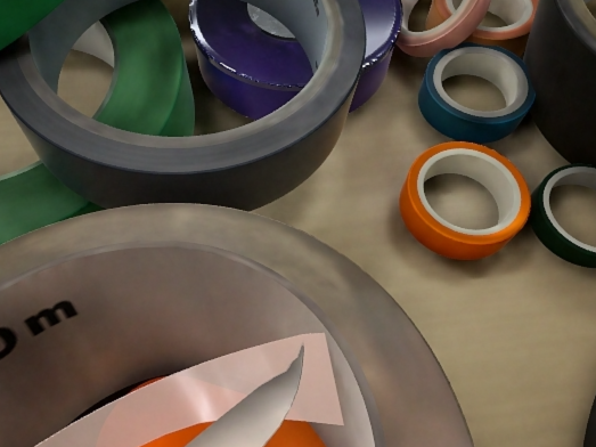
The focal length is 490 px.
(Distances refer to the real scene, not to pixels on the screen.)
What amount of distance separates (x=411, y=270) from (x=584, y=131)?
63 millimetres

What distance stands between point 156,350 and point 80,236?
0.121 feet

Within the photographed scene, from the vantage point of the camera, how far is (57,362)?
0.103 meters

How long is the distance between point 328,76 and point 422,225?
5.0cm

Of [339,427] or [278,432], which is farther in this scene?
[278,432]

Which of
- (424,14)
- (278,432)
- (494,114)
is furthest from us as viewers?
(424,14)

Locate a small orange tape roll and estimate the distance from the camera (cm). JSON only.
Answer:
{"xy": [425, 221], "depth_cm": 13.9}

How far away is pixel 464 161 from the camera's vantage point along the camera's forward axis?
0.501 feet

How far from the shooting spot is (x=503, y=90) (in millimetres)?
174

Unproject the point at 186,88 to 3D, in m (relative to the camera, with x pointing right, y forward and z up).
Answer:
(-0.035, 0.148, 0.042)

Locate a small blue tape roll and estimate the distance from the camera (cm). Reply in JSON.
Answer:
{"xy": [511, 80], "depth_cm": 16.8}

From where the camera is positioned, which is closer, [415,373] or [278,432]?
[415,373]

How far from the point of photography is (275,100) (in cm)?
15.4

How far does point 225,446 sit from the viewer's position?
6.8 centimetres

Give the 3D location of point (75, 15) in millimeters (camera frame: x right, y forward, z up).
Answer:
(-66, 139, 62)

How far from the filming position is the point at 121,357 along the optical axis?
11.4 cm

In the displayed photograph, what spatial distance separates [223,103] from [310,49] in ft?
0.123

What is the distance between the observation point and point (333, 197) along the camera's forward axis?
15.5 cm

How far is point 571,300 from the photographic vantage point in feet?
0.468
